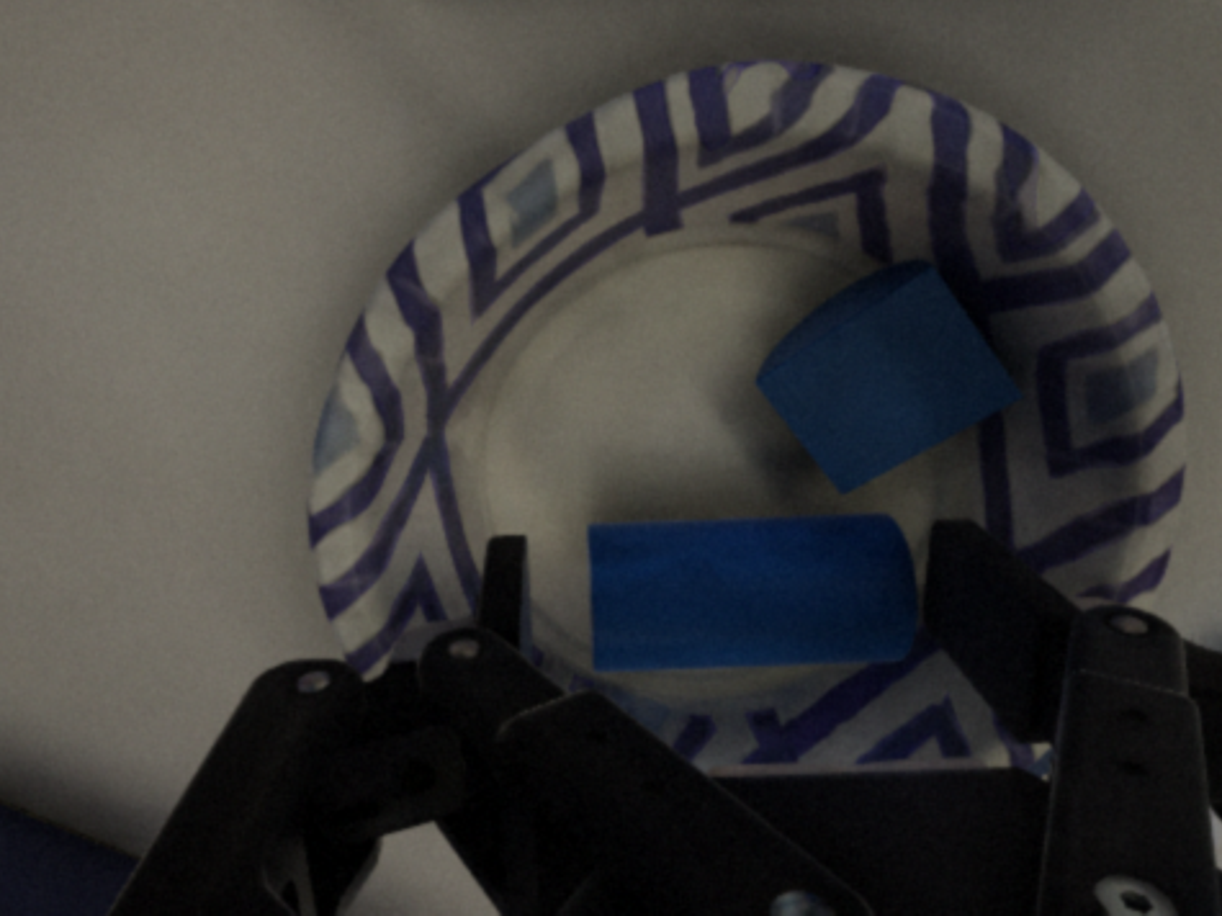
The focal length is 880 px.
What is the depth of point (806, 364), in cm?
16.1
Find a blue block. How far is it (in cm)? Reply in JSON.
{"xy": [670, 613], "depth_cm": 16.1}
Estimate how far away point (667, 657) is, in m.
0.165
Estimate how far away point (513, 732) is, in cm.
9.1
